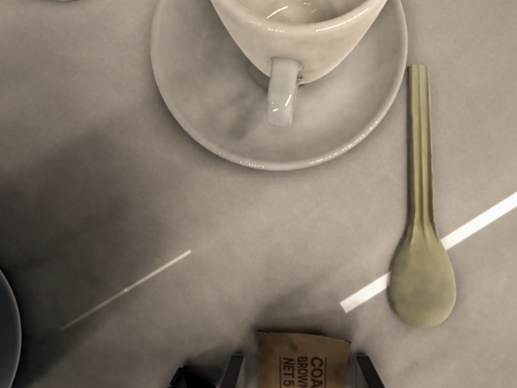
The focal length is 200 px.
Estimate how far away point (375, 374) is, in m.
0.096
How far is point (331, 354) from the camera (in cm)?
10.2
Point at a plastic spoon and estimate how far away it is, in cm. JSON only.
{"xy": [423, 283], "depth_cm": 10.1}
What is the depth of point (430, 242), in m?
0.106
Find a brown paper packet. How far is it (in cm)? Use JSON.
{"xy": [310, 368], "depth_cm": 10.4}
